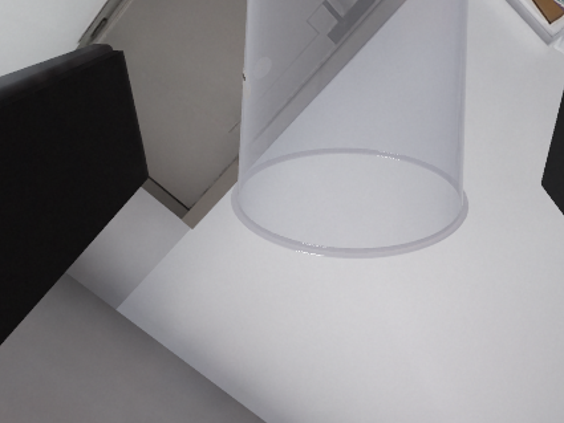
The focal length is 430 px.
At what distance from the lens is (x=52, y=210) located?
0.245 feet

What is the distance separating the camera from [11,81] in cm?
6.9

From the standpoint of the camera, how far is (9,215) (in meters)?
0.067

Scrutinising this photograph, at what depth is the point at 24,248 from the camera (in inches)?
2.75

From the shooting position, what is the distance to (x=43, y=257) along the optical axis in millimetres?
74

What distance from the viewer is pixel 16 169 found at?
6.7cm

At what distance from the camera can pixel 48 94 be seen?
0.071 metres

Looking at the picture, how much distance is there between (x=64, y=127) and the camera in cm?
7.5

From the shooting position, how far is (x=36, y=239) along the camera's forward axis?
7.2 centimetres
